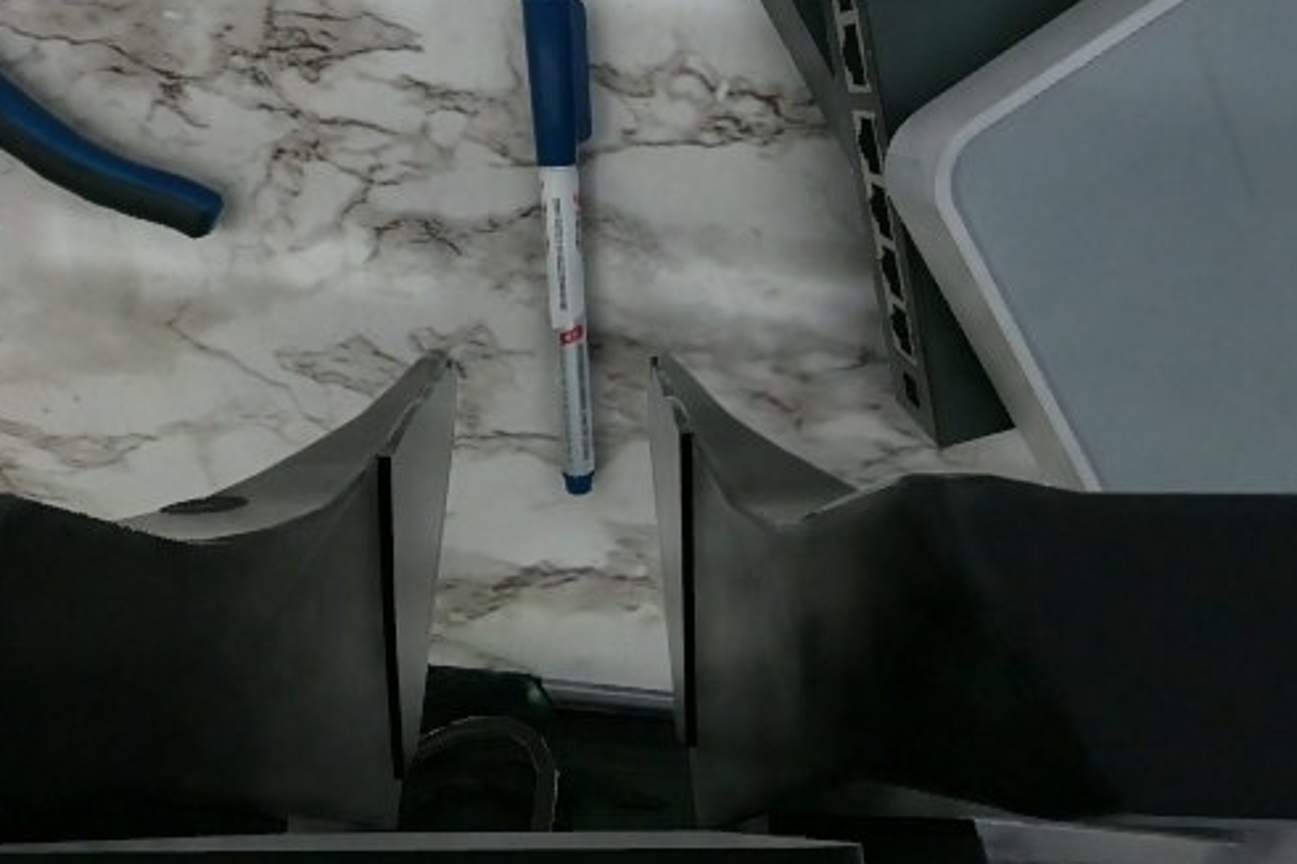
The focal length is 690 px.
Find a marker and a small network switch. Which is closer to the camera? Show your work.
Marker: at (571, 336), depth ≈ 19.5 cm
Small network switch: at (1234, 130), depth ≈ 11.1 cm
Depths: 11.1 < 19.5
Closer to the camera: small network switch
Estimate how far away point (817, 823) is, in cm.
6.5
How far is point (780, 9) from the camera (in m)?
0.160
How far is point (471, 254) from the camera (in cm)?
19.7
